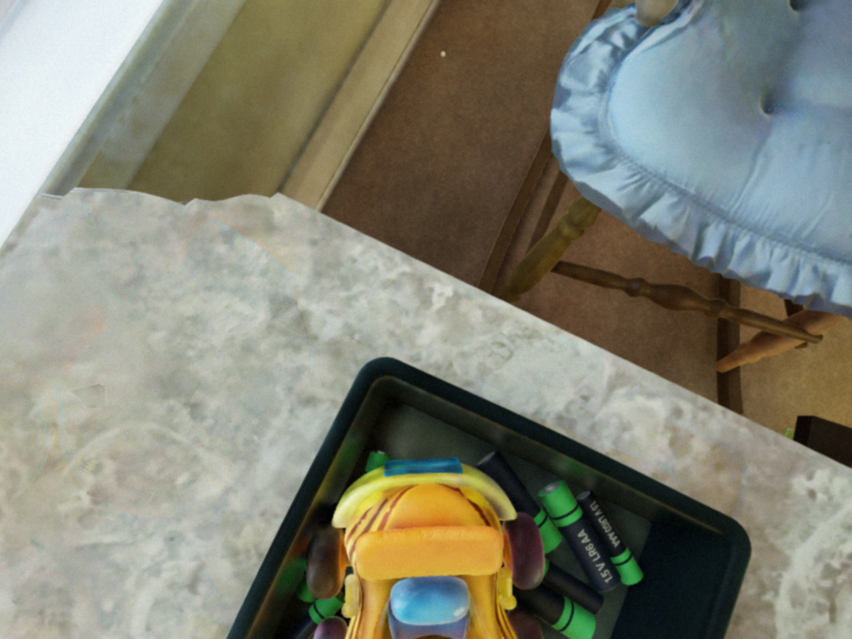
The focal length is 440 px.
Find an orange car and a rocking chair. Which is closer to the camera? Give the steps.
Orange car: pixel (435, 555), depth: about 14.2 cm
Rocking chair: pixel (730, 389), depth: about 74.0 cm
Compare the depths: 14.2 < 74.0
Closer: orange car
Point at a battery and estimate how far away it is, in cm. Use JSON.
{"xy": [620, 562], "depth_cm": 20.3}
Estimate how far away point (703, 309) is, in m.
0.57
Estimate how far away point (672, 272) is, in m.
0.84
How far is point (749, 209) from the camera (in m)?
0.36
